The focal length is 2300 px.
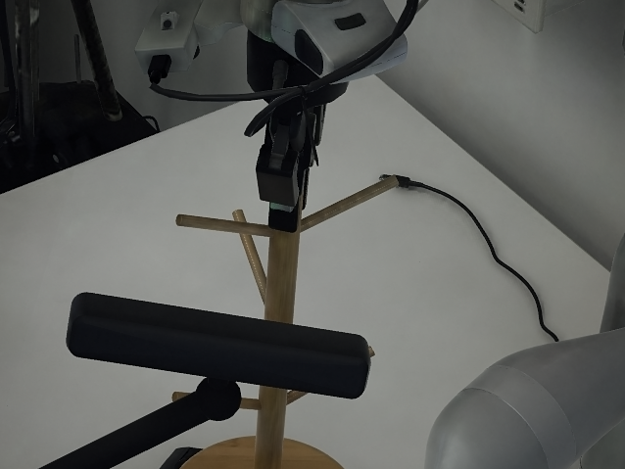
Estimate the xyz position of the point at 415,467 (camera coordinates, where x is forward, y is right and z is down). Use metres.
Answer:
(2.099, 0.094, 0.212)

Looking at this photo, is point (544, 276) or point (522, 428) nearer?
point (522, 428)

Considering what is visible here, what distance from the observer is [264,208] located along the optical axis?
7.774ft

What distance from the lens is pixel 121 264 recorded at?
2290 millimetres

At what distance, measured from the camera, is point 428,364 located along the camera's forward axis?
86.79 inches

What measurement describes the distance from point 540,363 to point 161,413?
15.72 inches

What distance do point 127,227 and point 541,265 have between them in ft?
1.376

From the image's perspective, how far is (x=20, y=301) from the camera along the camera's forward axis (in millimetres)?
2240

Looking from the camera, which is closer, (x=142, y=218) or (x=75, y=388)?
(x=75, y=388)

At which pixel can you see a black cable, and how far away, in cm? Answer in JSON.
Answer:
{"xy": [404, 179], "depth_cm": 240.0}

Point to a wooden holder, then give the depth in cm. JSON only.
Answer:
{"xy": [270, 285], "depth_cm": 175.7}

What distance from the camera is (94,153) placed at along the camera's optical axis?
2927 mm

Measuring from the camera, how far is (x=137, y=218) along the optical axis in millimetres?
2345

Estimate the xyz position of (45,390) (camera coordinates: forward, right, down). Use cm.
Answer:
(214.9, -24.9, 14.5)

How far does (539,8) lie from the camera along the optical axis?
85.15 inches

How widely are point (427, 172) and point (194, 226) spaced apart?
0.769 meters

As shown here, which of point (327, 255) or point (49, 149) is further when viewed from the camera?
point (49, 149)

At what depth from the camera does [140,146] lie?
2.436m

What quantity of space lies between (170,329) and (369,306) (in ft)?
3.172
